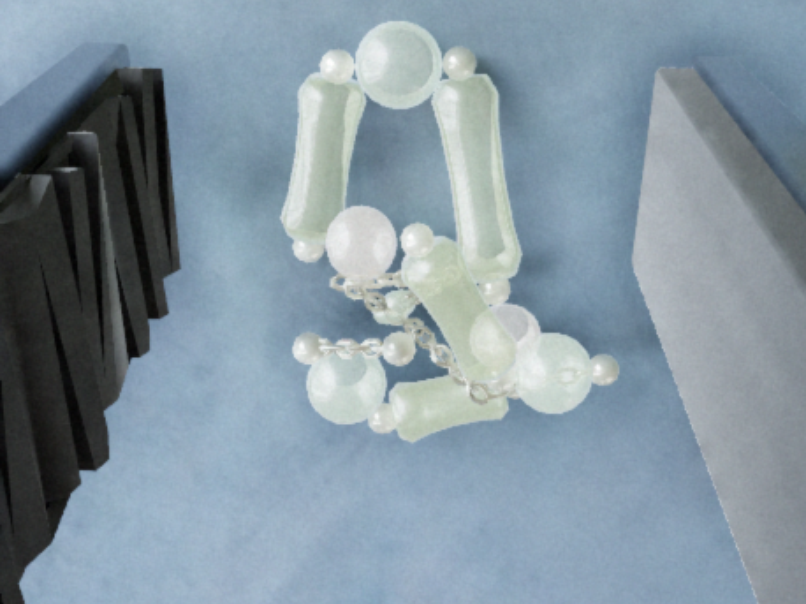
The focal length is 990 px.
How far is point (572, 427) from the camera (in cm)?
10.5
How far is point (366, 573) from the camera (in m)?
0.111
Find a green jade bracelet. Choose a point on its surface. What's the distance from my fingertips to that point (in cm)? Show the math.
Where the fingertips would meet: at (409, 164), depth ≈ 8.7 cm
Green jade bracelet: at (553, 379), depth ≈ 9.4 cm
Forward = object depth − fingertip depth = 9.4 − 8.7 = 0.7 cm
Right of the fingertips ≈ 1.3 cm
Down from the fingertips ≈ 2.0 cm
Straight-line distance = √(forward² + right² + down²) = √(0.7² + 1.3² + 2.0²) = 2.5 cm
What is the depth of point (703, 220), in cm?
6.8
